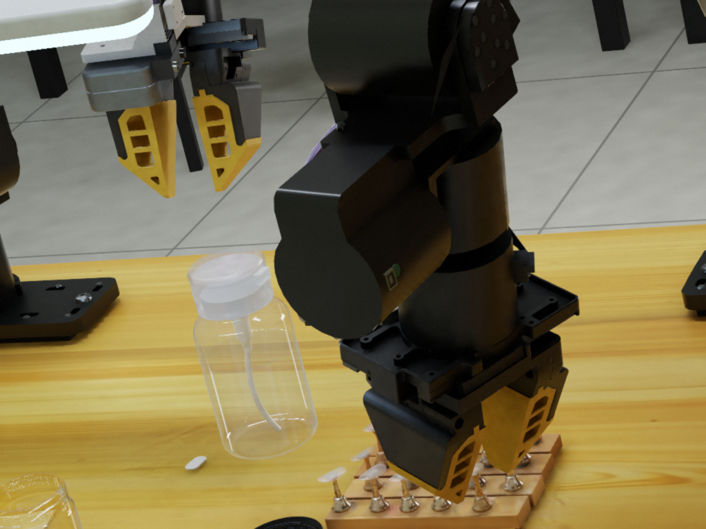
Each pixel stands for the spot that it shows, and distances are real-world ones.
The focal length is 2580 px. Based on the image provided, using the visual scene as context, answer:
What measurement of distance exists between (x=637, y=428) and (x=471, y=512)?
123 millimetres

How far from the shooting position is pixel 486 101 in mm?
1145

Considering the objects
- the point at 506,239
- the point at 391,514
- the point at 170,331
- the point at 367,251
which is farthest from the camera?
the point at 170,331

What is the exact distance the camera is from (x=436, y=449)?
1.221m

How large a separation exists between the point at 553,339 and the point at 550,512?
16.4 cm

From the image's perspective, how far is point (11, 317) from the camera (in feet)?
5.779

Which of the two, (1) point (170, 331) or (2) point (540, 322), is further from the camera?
(1) point (170, 331)

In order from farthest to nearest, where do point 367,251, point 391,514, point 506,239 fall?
point 391,514 → point 506,239 → point 367,251

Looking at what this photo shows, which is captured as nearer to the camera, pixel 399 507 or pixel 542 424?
pixel 542 424

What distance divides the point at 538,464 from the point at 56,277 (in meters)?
0.552

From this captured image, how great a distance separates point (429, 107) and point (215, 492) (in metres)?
0.402

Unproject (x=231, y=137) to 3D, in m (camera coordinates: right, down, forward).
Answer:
(-0.070, -0.074, 1.494)

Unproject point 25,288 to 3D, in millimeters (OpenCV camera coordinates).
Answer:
(-229, 17, 1805)

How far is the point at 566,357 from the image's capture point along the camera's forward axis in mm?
1546

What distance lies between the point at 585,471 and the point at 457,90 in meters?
0.342

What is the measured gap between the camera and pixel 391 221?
3.688 feet

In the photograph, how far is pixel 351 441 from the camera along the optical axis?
1.508 metres

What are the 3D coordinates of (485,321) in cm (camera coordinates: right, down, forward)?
(6.2, 2.7, 120.5)

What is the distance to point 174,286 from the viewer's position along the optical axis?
5.866 feet

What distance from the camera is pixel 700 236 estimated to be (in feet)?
5.461

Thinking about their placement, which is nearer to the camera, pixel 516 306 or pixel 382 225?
pixel 382 225

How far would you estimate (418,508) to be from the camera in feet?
4.578

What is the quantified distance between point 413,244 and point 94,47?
372mm
